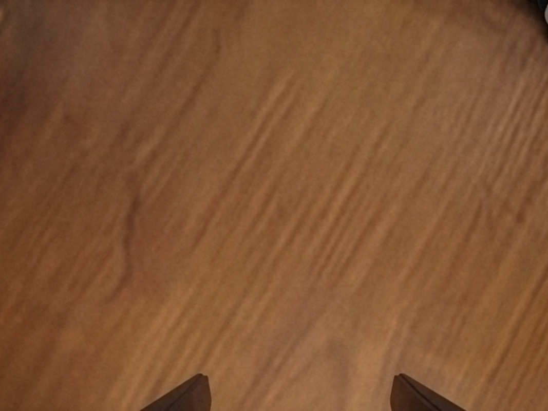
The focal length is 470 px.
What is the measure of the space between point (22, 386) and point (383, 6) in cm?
20.2

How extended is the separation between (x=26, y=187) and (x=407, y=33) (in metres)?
0.160

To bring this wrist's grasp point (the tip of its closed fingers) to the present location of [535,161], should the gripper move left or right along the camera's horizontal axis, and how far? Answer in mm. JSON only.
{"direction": "right", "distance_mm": 102}

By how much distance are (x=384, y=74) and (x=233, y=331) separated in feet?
0.388

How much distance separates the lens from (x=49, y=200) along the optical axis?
0.591 ft

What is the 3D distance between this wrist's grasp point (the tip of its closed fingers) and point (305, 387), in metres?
0.063

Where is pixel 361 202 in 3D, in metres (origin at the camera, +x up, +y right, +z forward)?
(0.001, 0.035, 0.186)

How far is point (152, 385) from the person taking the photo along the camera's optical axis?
0.179 m

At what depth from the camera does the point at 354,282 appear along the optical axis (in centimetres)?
18.5

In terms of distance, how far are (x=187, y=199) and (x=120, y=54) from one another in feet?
0.203

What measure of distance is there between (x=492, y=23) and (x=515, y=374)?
0.145m

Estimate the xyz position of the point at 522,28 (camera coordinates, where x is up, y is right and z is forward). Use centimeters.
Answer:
(7.4, 10.5, 19.3)

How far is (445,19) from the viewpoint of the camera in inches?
7.54

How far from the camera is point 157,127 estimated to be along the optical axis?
18.3cm

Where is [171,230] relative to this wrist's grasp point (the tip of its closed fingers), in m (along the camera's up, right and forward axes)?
(0.038, -0.046, 0.059)

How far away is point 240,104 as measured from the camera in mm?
186

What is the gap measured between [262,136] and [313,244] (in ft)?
0.154

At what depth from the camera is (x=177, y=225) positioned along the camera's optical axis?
0.597ft

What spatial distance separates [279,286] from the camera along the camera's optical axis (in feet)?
0.600

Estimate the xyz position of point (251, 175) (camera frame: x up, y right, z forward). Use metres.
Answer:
(0.012, -0.009, 0.184)

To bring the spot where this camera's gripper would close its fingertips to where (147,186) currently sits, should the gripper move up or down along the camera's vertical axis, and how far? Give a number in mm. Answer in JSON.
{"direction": "up", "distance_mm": 55}

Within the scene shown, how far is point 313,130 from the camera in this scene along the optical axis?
186mm
